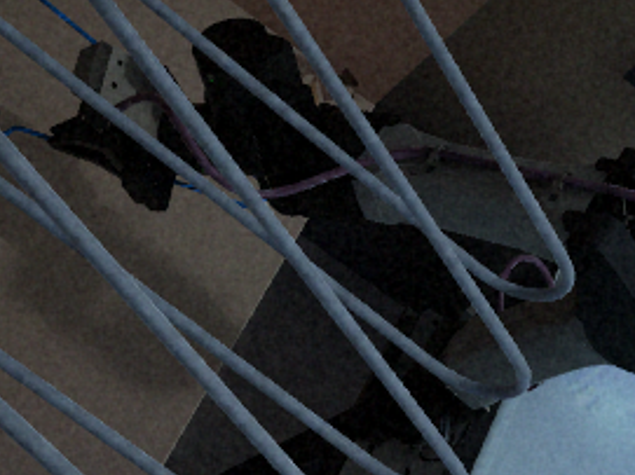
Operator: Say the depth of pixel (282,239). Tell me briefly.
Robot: About 228 millimetres from the camera.
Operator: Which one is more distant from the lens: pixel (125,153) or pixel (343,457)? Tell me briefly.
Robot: Pixel (343,457), by depth.
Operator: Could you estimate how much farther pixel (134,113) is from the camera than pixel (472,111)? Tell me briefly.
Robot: Just about 738 millimetres.
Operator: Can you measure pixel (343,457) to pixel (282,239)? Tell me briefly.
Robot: ~1006 millimetres
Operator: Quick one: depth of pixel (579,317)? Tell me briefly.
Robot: It's roughly 912 millimetres from the lens.
